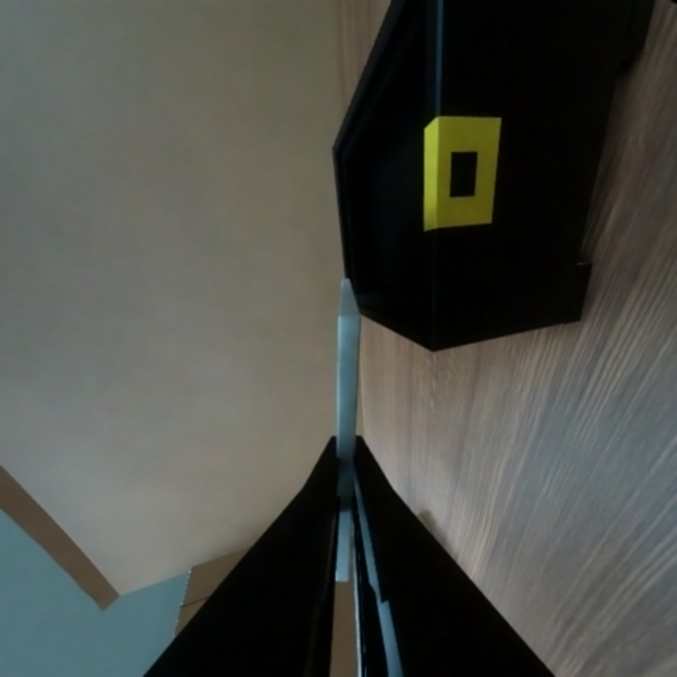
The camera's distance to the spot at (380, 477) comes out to 6.1 centimetres.
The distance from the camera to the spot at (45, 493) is 47.7 centimetres.
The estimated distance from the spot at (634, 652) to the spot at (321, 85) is 63.8 centimetres.
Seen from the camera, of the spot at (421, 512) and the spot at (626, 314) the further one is the spot at (421, 512).
